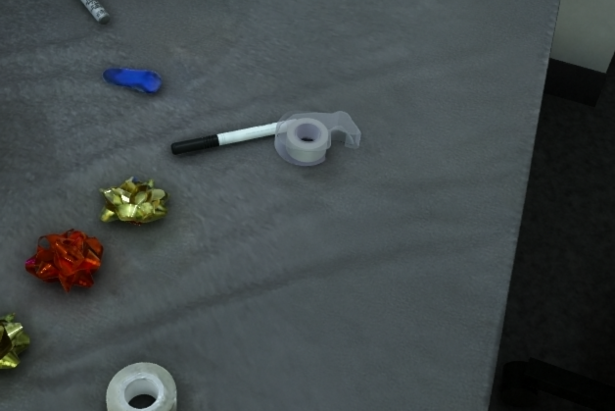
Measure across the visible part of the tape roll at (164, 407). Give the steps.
Real size ≈ 5.2 cm
Edge pixels: (106, 401), (176, 401)
Apparent size = 176 − 106 = 70 px
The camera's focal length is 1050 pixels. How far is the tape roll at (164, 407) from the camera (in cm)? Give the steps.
Distance from the camera = focal length × real size / apparent size = 1050 × 5.2 / 70 = 78.0 cm
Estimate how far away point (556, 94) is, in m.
2.162
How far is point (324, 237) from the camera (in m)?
0.974
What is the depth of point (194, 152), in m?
1.022
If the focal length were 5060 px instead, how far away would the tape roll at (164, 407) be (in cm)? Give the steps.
Distance from the camera = focal length × real size / apparent size = 5060 × 5.2 / 70 = 375.9 cm
